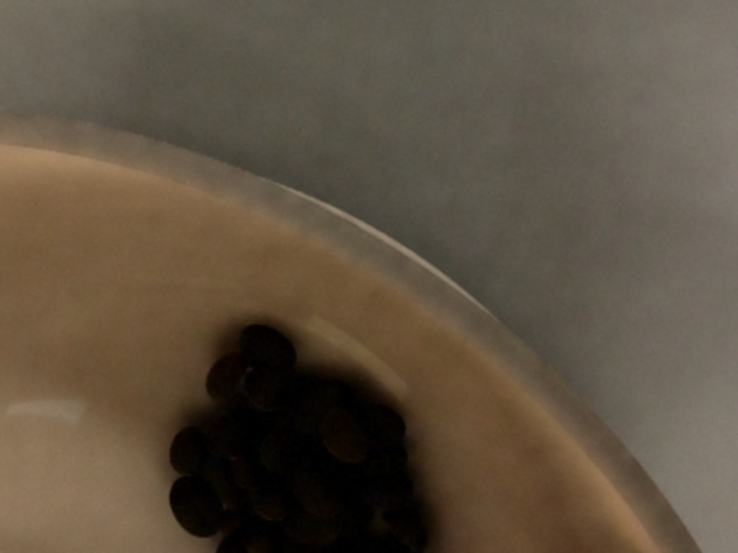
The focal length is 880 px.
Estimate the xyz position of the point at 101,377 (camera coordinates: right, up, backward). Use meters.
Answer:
(-0.046, -0.017, -0.149)

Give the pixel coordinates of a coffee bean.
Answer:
(386, 488)

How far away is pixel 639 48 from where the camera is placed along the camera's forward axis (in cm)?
13.0

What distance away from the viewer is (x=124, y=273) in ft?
0.449

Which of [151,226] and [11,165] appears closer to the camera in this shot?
[11,165]

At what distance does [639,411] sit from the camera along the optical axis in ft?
0.472

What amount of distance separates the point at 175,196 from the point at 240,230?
0.47 inches

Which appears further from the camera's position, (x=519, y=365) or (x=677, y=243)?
(x=677, y=243)

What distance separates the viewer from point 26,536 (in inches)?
6.21

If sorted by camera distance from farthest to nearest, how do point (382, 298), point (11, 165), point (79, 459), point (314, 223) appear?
1. point (79, 459)
2. point (382, 298)
3. point (11, 165)
4. point (314, 223)

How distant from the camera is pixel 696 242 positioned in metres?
0.136

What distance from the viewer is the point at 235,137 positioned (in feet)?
0.465

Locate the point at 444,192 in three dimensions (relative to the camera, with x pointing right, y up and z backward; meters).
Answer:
(0.012, 0.013, -0.139)

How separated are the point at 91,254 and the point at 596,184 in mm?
77

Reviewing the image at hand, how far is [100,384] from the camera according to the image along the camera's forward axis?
5.91 inches

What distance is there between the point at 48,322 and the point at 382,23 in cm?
7.2

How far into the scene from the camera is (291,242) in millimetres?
122

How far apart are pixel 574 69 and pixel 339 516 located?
0.078 metres
